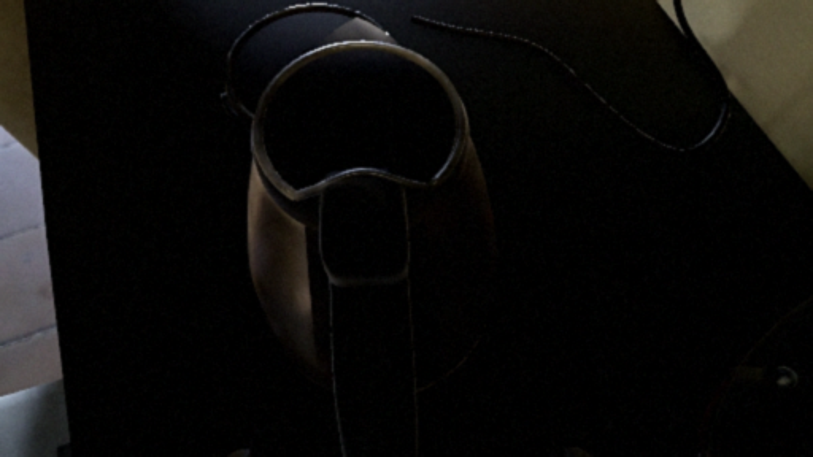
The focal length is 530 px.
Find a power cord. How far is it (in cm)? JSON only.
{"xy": [480, 34], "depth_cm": 48.9}
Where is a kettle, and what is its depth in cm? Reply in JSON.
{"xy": [339, 268], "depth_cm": 17.8}
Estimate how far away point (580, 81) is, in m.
0.462
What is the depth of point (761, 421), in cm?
28.2
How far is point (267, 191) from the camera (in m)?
0.203
